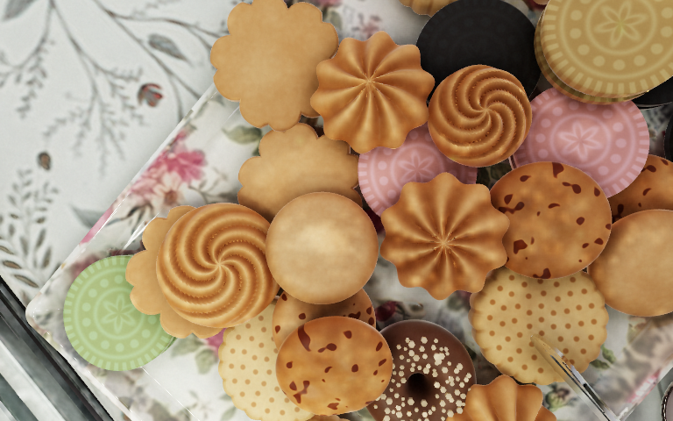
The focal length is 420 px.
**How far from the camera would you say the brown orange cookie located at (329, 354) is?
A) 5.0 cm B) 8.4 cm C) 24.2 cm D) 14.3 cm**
D)

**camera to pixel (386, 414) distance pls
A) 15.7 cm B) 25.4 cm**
A)

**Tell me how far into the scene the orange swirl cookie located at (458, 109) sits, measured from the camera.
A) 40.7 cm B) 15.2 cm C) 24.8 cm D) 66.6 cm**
B)

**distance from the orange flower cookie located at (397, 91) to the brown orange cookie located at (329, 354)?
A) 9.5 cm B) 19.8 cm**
A)

